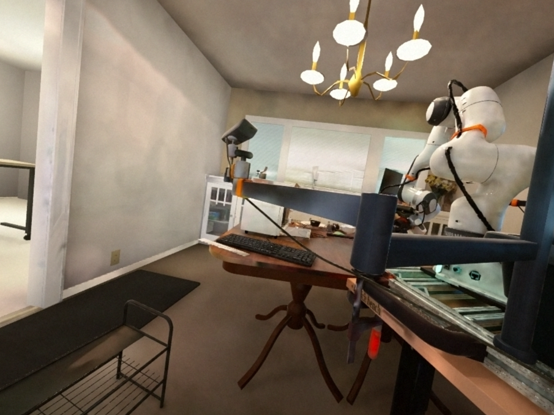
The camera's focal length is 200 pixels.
1. From where this photo was taken, how far away is the shoe rack located at (18, 395)? No need to be exact.
Close to 0.72 m.
2. Camera distance of pixel (345, 348)? No need to be exact.
I'd say 1.42 m.
3. How far away from the viewer does the black keyboard located at (251, 246) sit? No need to be exact.
0.90 m.
4. Given 0.19 m, is pixel (501, 149) nearer the camera than that?
no
5. Could you work out the distance between the shoe rack located at (18, 395) and the black keyboard located at (251, 246)? No need to be exact.
It's about 0.86 m.
6. Say which is nearer to the lens: pixel (512, 214) or pixel (386, 298).
Pixel (386, 298) is the nearer one.
7. How far is pixel (282, 322) from me, looking through this camera? No need to be exact.
Estimated at 1.23 m.
